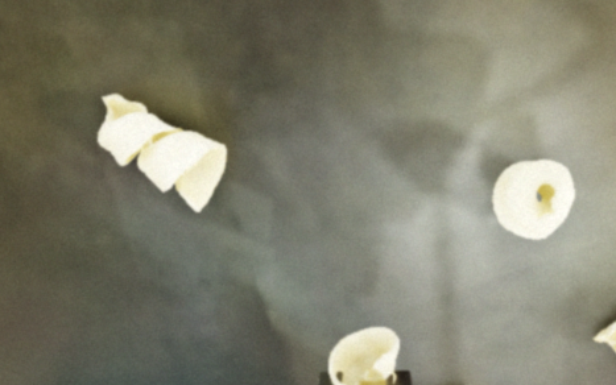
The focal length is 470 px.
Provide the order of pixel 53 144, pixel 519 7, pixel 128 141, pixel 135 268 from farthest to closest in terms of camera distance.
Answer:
pixel 135 268 → pixel 53 144 → pixel 128 141 → pixel 519 7

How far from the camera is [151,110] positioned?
0.152 metres

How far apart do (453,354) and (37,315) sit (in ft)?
0.541

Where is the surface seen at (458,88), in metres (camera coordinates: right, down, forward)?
(0.045, -0.031, 0.132)

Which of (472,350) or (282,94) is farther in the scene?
(472,350)

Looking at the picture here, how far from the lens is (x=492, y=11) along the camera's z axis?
4.69 inches

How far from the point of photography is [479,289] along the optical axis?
0.167 m

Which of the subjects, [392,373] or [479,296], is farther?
[479,296]

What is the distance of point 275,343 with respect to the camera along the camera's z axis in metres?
0.196

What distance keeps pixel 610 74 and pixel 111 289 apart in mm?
189

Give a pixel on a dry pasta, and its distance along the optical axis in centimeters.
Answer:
(197, 168), 15.7 centimeters

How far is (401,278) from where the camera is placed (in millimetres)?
170

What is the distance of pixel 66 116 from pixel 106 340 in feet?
0.320

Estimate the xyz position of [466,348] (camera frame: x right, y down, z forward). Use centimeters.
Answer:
(6.2, 6.0, 18.2)

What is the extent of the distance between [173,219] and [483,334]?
4.79 inches

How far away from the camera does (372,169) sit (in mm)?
150

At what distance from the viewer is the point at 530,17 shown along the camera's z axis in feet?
0.387

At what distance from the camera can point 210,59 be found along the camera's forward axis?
14.1cm
